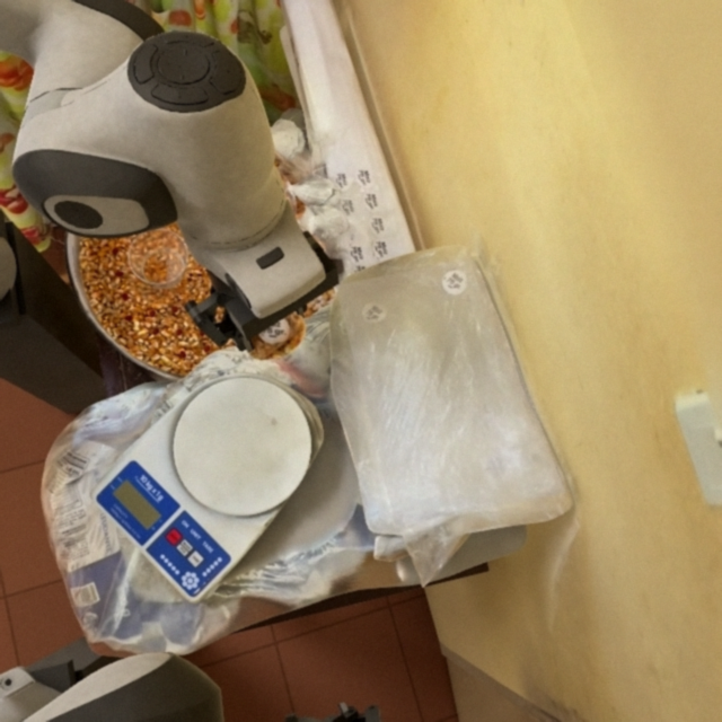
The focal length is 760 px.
1. Could you estimate how far the clear plastic bag near (x=443, y=413) is from the camera?
80 cm
2. How far into the scene is the clear plastic cup near (x=146, y=248), counting from the camera?
103 cm
3. how far past the spot at pixel (x=91, y=698) is the spot at pixel (x=289, y=7), depth-wise
65 cm
4. The round metal bowl near (x=71, y=257) — depth?
98 cm
